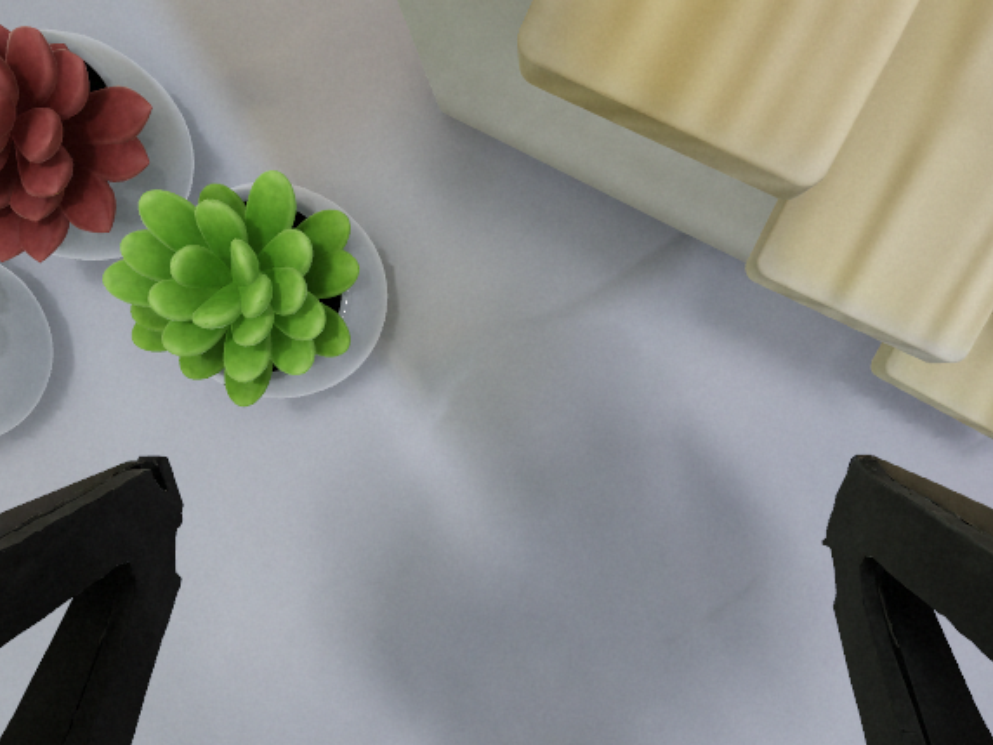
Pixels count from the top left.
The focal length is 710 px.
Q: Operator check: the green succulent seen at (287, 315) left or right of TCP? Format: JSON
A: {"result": "left"}
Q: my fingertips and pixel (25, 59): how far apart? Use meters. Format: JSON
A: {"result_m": 0.174}
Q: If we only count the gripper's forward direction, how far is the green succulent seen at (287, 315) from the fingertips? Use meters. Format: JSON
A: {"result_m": 0.093}
